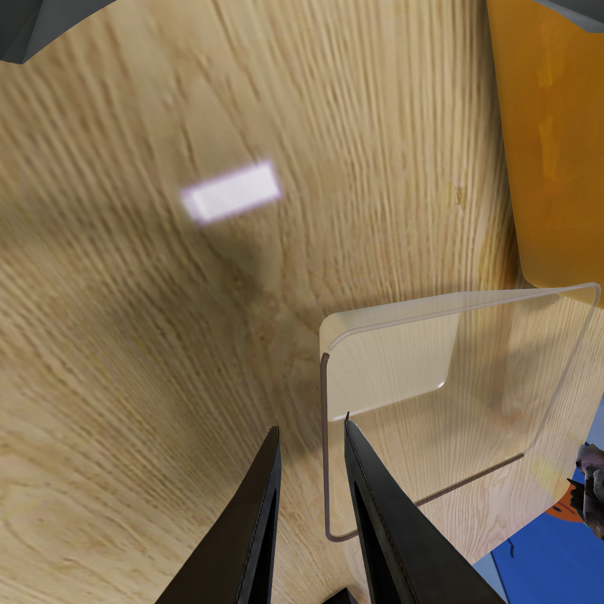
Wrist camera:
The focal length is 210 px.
For pixel (580, 32) versus pixel (582, 253), the deeper object is pixel (582, 253).
Comparing how far pixel (578, 196) and pixel (574, 277) are from the camera, the farther is pixel (574, 277).
Looking at pixel (555, 35) and pixel (563, 223), the one further back is pixel (563, 223).
